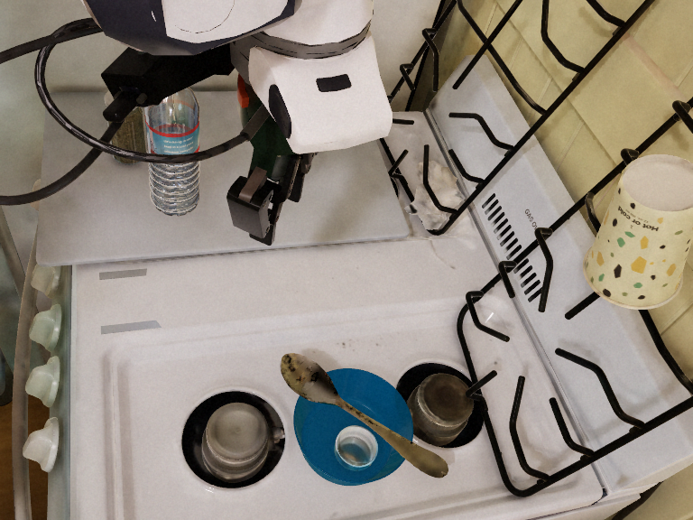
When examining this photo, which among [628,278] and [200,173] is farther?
[200,173]

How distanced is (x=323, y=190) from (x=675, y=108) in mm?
426

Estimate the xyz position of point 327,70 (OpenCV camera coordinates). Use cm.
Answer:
(-1.2, -11.2, 37.5)

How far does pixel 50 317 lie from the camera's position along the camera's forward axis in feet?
2.267

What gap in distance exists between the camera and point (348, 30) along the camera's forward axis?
1.209 ft

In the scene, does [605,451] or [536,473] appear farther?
[536,473]

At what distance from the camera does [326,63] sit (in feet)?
1.235

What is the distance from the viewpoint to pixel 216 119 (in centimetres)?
87.1

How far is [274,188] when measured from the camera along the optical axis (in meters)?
0.501

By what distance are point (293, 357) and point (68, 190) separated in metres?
0.346

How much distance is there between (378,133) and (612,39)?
0.379 meters

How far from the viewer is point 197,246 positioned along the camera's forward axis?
0.732m

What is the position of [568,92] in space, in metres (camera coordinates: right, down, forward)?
(0.238, -0.179, 0.676)

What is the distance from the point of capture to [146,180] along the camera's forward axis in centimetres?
78.0

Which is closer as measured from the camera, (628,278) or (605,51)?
(628,278)

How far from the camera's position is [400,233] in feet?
2.642

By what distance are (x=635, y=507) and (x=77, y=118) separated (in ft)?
2.741
